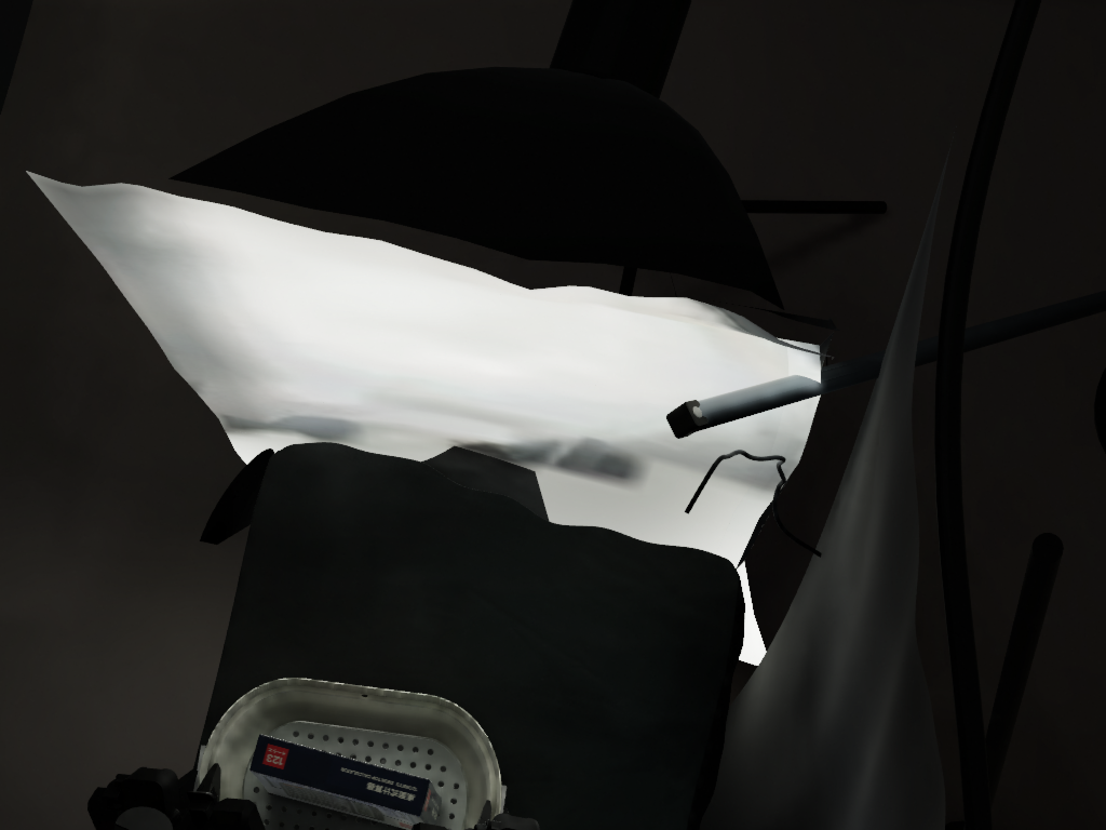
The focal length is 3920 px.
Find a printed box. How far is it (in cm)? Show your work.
Position in the image: (394, 804)
Opposite edges: (252, 760), (439, 810)
Size in pixels = sqrt((439 - 252)**2 + (810 - 760)**2) = 194 px
Physical size ~ 20.2 cm
Distance from the camera = focal length * physical size / size in pixels = 3920 * 20.2 / 194 = 408.2 cm
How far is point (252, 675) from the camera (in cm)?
408.2
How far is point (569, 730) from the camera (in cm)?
404.6
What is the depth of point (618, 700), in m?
4.050
